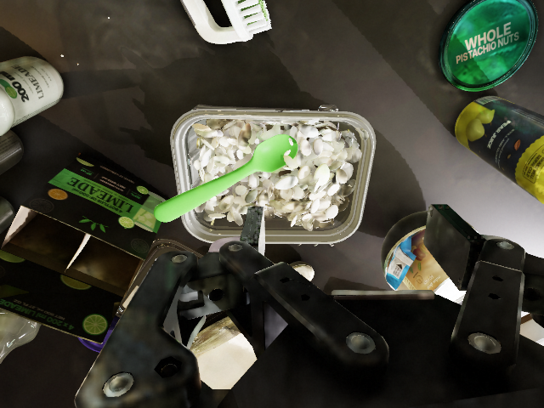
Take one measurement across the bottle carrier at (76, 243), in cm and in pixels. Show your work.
True size ≈ 16.9 cm
Endpoints: (37, 322), (114, 169)
Size in pixels = √((114 - 37)² + (322 - 169)²) = 171 px
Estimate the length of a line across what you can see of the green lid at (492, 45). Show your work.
True size ≈ 9.2 cm
Endpoints: (439, 45), (532, 45)
Size in pixels = 532 - 439 = 93 px
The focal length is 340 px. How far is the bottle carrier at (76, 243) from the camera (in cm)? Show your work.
Depth = focal length · true size / size in pixels = 340 · 16.9 / 171 = 33.6 cm
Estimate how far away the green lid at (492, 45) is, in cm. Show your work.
Depth = focal length · true size / size in pixels = 340 · 9.2 / 93 = 33.6 cm
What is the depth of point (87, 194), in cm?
33.0
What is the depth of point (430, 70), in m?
0.34
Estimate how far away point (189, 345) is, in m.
0.11
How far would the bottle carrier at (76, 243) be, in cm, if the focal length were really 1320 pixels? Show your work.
Depth = focal length · true size / size in pixels = 1320 · 16.9 / 171 = 130.5 cm
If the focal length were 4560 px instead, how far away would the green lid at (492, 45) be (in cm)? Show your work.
Depth = focal length · true size / size in pixels = 4560 · 9.2 / 93 = 451.1 cm
